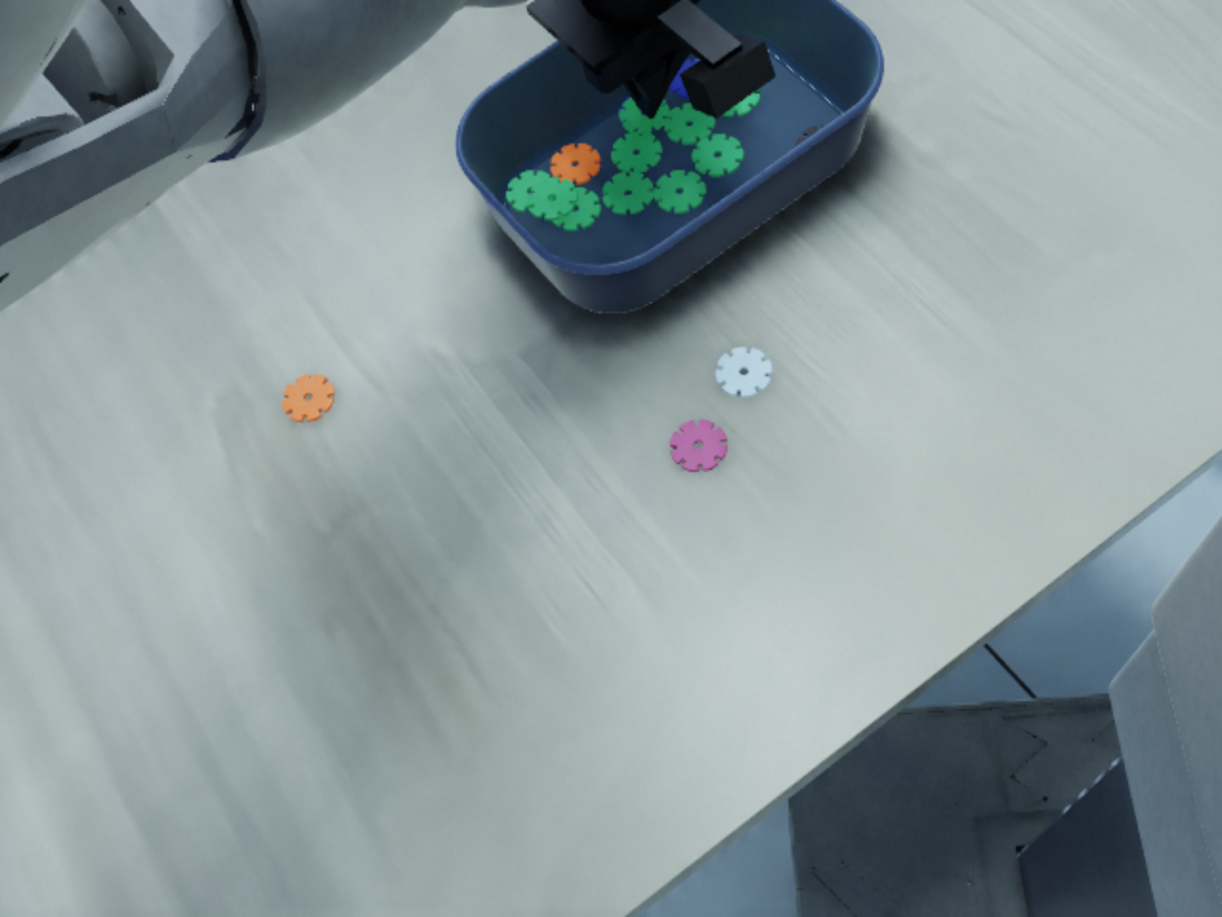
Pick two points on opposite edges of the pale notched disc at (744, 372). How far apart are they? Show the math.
Actual size ≈ 3.3 cm
Endpoints: (716, 372), (773, 372)
Apparent size = 773 - 716 = 57 px
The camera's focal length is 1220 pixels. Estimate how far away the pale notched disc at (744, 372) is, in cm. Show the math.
Distance = focal length · actual size / apparent size = 1220 · 3.3 / 57 = 70.6 cm
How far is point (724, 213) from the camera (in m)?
0.70
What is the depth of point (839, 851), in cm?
106.2
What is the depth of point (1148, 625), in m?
1.36
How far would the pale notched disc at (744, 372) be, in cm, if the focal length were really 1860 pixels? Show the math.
Distance = focal length · actual size / apparent size = 1860 · 3.3 / 57 = 107.7 cm
